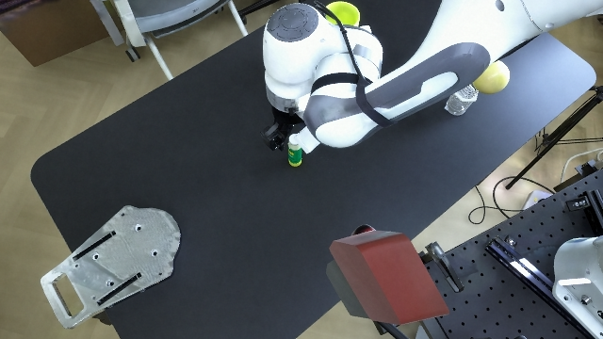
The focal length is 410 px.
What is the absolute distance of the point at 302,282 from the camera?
2.811ft

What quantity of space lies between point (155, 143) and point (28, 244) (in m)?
1.03

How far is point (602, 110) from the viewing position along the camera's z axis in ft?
6.22

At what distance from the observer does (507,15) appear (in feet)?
1.36

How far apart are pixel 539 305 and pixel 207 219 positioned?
0.70 meters

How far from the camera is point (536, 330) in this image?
796 millimetres

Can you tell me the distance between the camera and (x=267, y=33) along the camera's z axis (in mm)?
564

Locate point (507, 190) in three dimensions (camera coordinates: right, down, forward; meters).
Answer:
(0.867, 0.089, 1.732)

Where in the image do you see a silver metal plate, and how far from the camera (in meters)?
(133, 245), 0.867 meters

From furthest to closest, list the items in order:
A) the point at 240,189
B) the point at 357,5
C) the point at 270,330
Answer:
the point at 357,5, the point at 240,189, the point at 270,330

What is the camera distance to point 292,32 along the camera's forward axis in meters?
0.55

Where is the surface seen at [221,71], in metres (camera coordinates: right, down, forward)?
(-0.207, -0.257, 1.072)

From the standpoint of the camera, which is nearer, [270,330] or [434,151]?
[270,330]

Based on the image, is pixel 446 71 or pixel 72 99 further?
pixel 72 99

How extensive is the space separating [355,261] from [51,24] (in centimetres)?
203.0

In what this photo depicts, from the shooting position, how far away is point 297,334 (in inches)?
32.10

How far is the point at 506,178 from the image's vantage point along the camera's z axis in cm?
174.7

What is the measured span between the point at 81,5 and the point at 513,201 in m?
2.07
